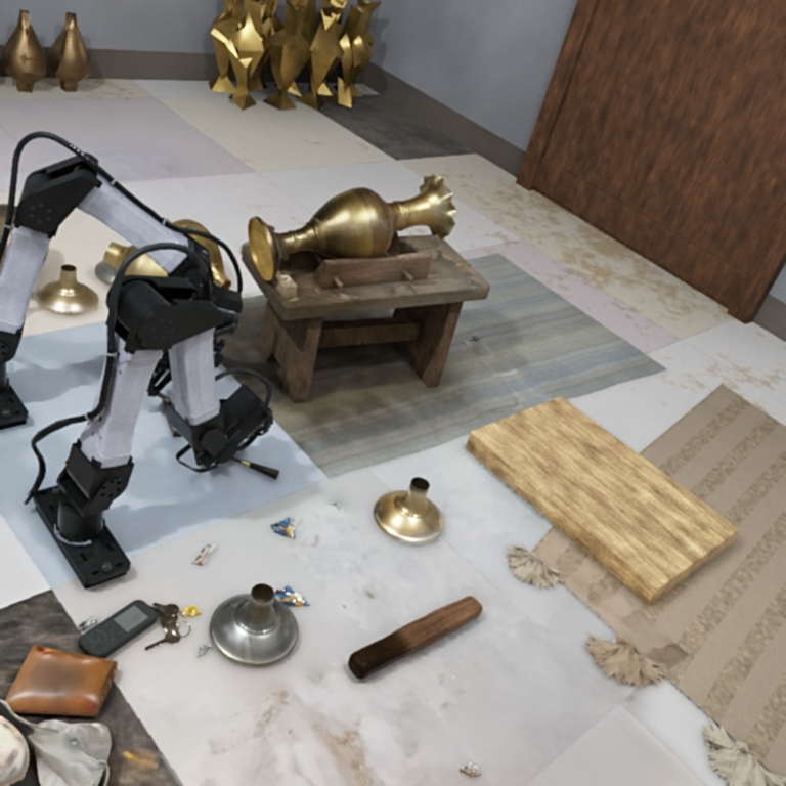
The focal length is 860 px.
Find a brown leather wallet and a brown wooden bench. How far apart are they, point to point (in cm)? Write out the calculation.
Brown leather wallet: pixel (91, 682), depth ~ 108.2 cm
Brown wooden bench: pixel (290, 324), depth ~ 167.9 cm
Gap across the image ~ 52.8 cm
Depth gap = 167.9 - 108.2 = 59.7 cm
Total distance = sqrt(gap across the image**2 + depth gap**2) = sqrt(52.8**2 + 59.7**2) = 79.7 cm
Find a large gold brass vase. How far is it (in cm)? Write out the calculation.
Position in the image: (343, 231)
Edges: (249, 247), (454, 204)
Apparent span = sqrt((454 - 249)**2 + (247 - 204)**2) = 209 px
Physical span ~ 40.1 cm
Distance from the camera = focal length * physical span / apparent span = 860 * 40.1 / 209 = 165.0 cm
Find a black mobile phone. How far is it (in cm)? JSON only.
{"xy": [119, 634], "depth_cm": 116.3}
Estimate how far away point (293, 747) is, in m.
1.107
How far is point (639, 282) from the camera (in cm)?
264.1
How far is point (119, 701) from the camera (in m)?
1.100
